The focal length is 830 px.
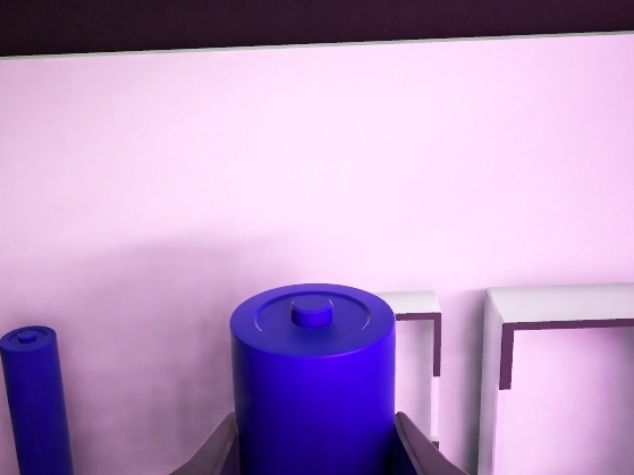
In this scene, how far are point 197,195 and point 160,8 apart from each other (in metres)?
0.045

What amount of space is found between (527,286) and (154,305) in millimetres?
96

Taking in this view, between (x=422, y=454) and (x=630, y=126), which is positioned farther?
(x=630, y=126)

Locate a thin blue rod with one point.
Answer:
(39, 439)

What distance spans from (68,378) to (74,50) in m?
0.086

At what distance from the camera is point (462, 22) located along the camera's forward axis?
0.195 meters

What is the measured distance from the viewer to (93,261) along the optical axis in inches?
8.22

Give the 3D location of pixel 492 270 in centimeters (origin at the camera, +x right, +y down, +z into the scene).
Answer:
(4.5, 0.8, 21.0)

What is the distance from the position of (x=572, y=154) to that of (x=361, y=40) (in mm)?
57

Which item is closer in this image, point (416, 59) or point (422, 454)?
point (422, 454)

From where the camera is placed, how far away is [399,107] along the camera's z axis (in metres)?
0.195

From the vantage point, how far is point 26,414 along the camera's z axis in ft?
0.683

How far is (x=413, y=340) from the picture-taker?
0.216 metres

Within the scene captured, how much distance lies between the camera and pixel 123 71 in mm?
192

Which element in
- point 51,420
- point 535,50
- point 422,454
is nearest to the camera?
point 422,454

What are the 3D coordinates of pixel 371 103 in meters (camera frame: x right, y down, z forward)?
(0.013, -0.031, 0.195)

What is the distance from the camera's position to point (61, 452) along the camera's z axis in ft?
0.709

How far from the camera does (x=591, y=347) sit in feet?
0.708
